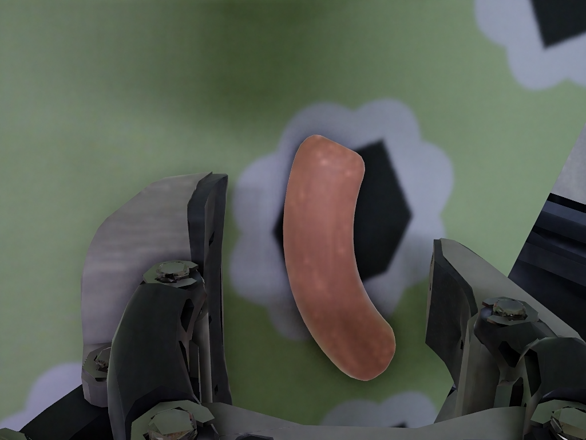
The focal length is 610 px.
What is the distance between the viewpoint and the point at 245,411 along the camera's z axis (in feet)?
0.241

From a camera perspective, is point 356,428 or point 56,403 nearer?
point 356,428

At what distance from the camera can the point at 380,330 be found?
165mm

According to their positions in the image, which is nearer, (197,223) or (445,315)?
(197,223)

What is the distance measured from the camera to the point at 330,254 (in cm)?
15.4

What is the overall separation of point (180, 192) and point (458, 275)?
0.057 meters

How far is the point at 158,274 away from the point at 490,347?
0.169 ft

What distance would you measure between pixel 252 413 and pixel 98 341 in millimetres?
39

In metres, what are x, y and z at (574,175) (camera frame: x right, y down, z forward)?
(0.220, -0.035, 0.475)

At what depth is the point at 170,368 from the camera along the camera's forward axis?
0.231 ft

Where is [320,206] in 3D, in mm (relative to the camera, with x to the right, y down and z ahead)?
(7, -3, 151)

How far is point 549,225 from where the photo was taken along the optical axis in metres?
0.523

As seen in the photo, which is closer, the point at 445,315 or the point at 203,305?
the point at 203,305

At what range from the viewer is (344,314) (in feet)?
0.521

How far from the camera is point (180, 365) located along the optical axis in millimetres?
72

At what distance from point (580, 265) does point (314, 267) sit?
18.64 inches

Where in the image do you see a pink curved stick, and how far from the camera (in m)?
(339, 313), 0.158 m

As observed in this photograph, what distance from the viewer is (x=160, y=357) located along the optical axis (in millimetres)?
72
